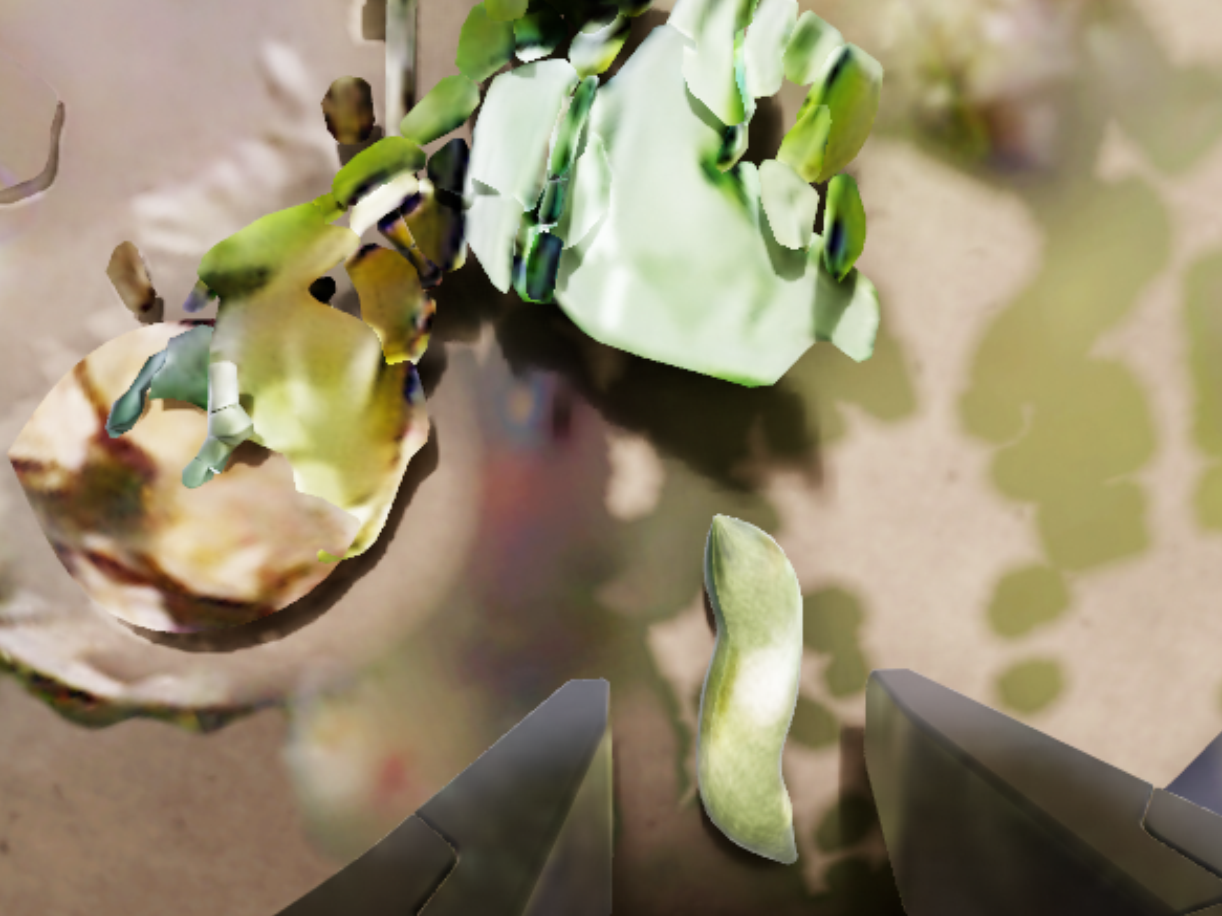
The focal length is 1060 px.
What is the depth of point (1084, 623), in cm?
11.9
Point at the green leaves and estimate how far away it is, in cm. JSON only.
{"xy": [705, 252], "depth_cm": 9.6}
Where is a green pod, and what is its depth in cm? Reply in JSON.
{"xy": [764, 673], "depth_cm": 11.1}
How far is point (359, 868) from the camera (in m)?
0.065
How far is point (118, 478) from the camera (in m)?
0.104
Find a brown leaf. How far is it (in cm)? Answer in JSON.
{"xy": [137, 543], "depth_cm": 10.6}
